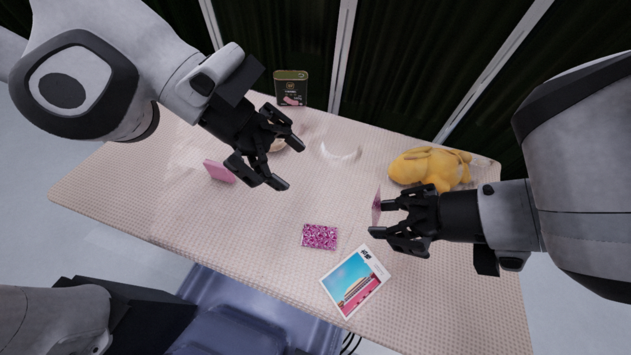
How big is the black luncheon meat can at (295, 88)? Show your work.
Physical size ≈ 11.0 cm
Endpoints: (275, 88), (307, 88)
Size in pixels = 307 - 275 = 32 px
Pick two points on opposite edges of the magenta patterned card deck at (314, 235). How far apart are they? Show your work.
Physical size ≈ 8.6 cm
Endpoints: (302, 234), (336, 239)
Size in pixels = √((336 - 302)² + (239 - 234)²) = 34 px
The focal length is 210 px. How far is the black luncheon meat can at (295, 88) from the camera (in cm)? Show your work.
Distance = focal length × physical size / size in pixels = 210 × 11.0 / 32 = 72.2 cm
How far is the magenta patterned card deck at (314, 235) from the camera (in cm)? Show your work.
Distance = focal length × physical size / size in pixels = 210 × 8.6 / 34 = 53.1 cm
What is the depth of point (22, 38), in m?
0.267
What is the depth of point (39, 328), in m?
0.311
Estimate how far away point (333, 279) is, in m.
0.473
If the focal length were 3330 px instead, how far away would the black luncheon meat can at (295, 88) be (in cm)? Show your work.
Distance = focal length × physical size / size in pixels = 3330 × 11.0 / 32 = 1144.7 cm
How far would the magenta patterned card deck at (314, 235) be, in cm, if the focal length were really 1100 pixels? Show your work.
Distance = focal length × physical size / size in pixels = 1100 × 8.6 / 34 = 278.2 cm
